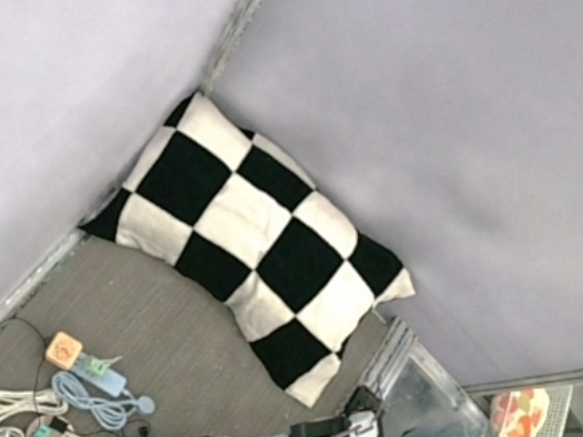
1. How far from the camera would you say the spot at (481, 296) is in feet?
4.0
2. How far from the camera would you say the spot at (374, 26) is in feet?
2.9
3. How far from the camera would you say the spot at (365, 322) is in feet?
4.6
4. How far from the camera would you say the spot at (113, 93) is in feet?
2.5
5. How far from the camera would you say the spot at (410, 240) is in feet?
4.0
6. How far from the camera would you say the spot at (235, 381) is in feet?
3.9
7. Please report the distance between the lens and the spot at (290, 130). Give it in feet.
3.9
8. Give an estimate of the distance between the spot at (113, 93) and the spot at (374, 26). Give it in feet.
1.4
